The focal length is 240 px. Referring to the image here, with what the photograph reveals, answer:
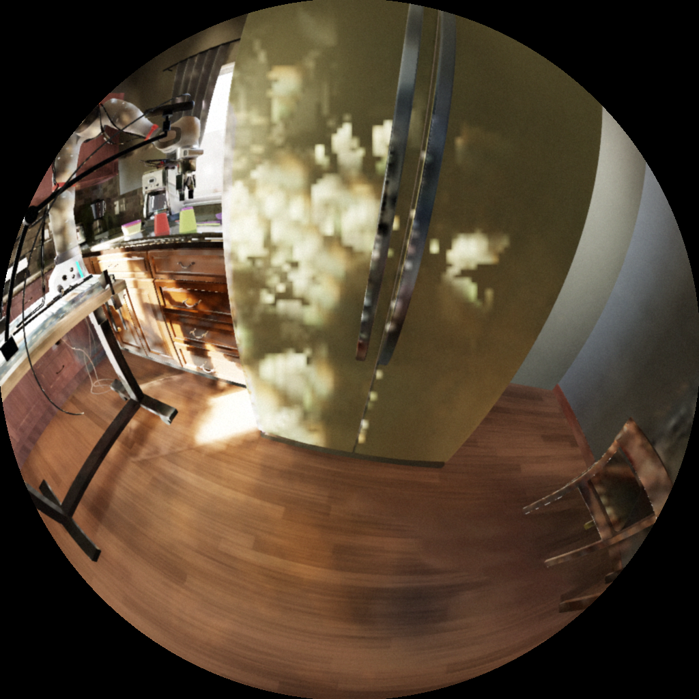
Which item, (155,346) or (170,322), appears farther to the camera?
(155,346)

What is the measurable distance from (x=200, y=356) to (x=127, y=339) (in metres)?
0.73

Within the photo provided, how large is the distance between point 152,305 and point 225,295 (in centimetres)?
52.5

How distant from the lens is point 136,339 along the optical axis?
113.2 cm

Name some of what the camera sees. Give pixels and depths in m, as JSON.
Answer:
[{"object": "chair", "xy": [589, 479], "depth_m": 0.549}, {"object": "drawer", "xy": [195, 263], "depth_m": 0.767}, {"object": "cupboard door", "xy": [144, 293], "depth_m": 0.892}]

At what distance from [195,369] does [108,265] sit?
2.639 ft

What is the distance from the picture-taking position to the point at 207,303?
0.88 m

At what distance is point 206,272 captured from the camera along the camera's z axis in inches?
31.02

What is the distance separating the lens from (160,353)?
116.1 centimetres

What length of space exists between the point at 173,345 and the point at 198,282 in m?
0.50

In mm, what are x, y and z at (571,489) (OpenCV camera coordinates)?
(972, 614, 607)

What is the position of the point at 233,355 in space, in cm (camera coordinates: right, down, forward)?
(-53.9, 2.7, 104.1)

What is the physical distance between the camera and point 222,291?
83.2 centimetres

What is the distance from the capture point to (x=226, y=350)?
40.55 inches

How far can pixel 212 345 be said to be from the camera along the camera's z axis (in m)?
1.03

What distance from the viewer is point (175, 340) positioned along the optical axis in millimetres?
1055

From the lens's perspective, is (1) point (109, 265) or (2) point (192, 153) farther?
(1) point (109, 265)
